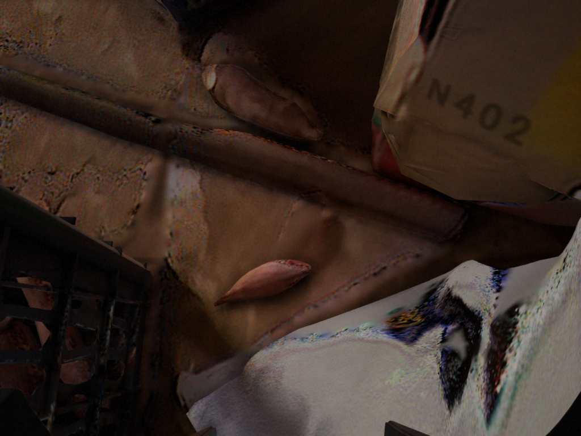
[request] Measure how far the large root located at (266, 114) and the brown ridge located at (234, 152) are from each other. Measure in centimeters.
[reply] The estimated distance from the brown ridge located at (234, 152) to the large root located at (266, 114) is 5 cm.
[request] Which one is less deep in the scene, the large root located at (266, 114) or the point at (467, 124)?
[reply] Checking the large root located at (266, 114) against the point at (467, 124), the one with less depth is the point at (467, 124).
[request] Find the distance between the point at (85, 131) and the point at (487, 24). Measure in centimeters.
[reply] The point at (85, 131) and the point at (487, 24) are 42 cm apart.
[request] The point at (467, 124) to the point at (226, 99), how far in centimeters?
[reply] The point at (467, 124) and the point at (226, 99) sit about 26 cm from each other.
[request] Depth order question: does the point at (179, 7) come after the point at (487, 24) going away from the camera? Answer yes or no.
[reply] yes
